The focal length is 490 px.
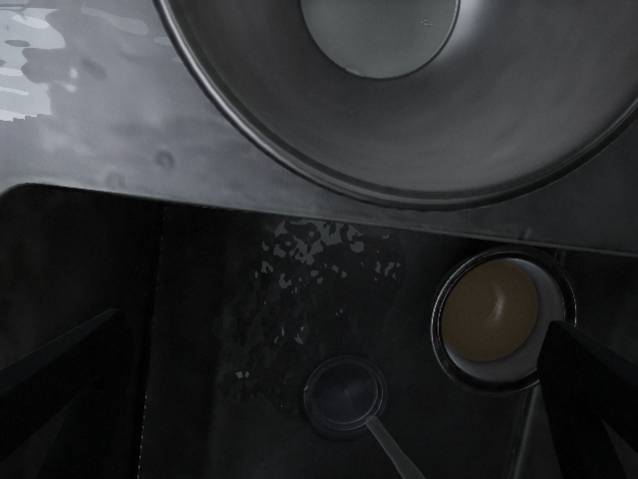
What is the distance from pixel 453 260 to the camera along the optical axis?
59.7cm

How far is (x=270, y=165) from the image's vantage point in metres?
0.23

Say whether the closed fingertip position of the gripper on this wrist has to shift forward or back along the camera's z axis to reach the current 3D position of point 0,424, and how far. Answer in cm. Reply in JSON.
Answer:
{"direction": "back", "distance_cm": 3.9}

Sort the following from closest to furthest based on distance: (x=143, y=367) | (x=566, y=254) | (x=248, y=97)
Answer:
(x=248, y=97)
(x=143, y=367)
(x=566, y=254)

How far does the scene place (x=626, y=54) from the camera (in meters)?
0.17

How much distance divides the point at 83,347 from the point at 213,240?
1.551ft

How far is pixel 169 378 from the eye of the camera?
0.58 metres

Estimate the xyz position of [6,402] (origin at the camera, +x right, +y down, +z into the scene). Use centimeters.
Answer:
(-4.5, 2.4, 7.2)

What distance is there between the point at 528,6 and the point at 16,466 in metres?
0.35

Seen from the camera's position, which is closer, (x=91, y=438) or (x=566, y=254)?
(x=91, y=438)

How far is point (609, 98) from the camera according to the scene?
0.17 meters

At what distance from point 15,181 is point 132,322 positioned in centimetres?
32.7

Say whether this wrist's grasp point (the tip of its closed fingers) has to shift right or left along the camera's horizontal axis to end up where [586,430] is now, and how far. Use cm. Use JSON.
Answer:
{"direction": "right", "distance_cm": 4.8}

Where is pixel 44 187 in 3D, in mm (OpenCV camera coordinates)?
(-121, -23, 217)

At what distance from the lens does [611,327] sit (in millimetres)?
526

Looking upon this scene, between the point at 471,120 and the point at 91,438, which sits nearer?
the point at 91,438

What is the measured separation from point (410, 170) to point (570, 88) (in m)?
0.07

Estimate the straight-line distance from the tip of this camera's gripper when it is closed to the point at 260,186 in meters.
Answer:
0.13

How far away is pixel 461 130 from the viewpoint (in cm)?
20.4

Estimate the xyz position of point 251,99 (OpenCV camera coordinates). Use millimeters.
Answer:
(-23, -48, 168)

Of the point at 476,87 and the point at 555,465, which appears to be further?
the point at 555,465

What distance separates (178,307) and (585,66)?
0.48 meters

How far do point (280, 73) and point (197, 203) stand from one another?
0.227ft

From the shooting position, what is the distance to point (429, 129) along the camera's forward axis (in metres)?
0.21

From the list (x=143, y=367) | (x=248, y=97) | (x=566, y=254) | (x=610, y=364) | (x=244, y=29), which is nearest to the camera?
(x=610, y=364)

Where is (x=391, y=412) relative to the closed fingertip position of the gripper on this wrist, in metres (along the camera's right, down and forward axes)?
(0.089, 0.198, 0.516)

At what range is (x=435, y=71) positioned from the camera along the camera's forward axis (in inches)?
8.85
